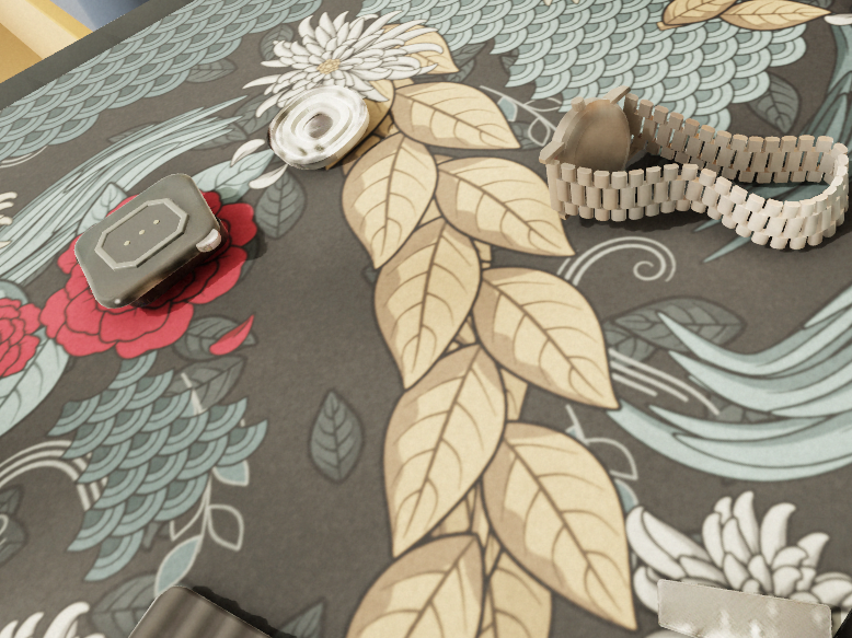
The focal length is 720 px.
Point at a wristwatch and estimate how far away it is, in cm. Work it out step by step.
Pixel: (587, 128)
Opposite edges: (546, 146), (848, 187)
Apparent size = √((848 − 546)² + (187 − 146)²) = 305 px
Real size ≈ 7.9 cm
Depth = focal length × real size / apparent size = 720 × 7.9 / 305 = 18.6 cm
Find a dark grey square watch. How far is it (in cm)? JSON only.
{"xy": [173, 219], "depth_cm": 22.3}
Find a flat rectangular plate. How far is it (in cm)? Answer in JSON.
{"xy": [801, 637], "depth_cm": 13.4}
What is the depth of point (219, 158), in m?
0.261
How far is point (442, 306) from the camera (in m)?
0.201
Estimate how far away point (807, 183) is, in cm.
20.9
